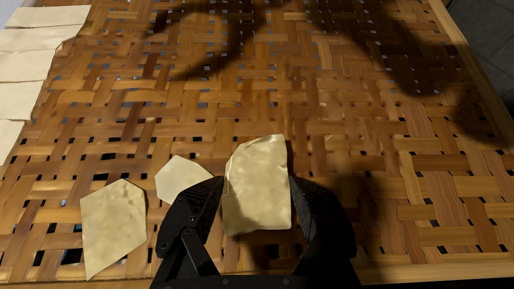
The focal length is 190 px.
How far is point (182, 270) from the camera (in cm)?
10.0
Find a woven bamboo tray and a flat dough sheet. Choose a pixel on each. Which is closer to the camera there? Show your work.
Woven bamboo tray: at (327, 124), depth ≈ 25.5 cm
Flat dough sheet: at (255, 170), depth ≈ 19.9 cm
Compare the depths: 19.9 < 25.5
Closer: flat dough sheet
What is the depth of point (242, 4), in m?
0.348
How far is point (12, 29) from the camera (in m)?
0.305
